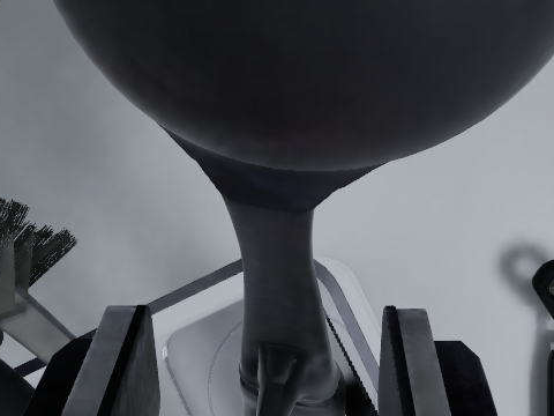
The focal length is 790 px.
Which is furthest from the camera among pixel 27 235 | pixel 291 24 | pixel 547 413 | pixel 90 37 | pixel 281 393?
pixel 547 413

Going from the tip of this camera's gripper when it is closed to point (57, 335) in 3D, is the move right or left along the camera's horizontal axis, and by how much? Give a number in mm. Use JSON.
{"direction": "left", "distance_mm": 48}

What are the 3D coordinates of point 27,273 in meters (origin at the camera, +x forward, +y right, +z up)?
(0.162, -0.051, -0.013)

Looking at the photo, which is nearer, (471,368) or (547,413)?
(471,368)

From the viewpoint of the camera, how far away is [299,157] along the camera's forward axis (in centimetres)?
12.4

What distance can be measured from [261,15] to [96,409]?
5.4 centimetres

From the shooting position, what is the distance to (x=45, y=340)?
0.586 ft

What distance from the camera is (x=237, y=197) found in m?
0.14

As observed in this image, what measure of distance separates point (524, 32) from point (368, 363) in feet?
0.31

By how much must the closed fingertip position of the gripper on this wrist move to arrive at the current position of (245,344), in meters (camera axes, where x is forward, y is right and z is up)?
(0.088, -0.007, -0.013)

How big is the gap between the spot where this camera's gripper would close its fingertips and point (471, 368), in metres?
0.03

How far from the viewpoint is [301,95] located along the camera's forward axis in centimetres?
11.0

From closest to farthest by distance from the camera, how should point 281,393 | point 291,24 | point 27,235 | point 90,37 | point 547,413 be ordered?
point 291,24 < point 90,37 < point 27,235 < point 281,393 < point 547,413

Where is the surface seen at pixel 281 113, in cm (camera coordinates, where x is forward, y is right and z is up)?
(11.4, 0.1, 1.4)

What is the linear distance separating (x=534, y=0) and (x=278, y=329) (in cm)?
11.7

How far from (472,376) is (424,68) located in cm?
4.4

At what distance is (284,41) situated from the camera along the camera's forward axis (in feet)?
0.34

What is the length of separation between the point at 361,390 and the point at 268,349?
0.124 feet

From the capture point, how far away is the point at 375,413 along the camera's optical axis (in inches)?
8.56

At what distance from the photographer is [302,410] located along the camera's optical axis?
0.787ft

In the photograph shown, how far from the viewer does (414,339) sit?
0.370ft

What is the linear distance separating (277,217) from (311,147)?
2.7 cm

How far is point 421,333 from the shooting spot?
114 mm

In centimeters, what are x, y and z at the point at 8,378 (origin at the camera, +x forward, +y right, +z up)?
(18.6, -6.3, -4.0)

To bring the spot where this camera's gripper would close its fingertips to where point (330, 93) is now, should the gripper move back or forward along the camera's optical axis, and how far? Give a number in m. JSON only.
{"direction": "back", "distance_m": 0.020}

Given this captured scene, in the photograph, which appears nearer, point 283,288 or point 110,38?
point 110,38
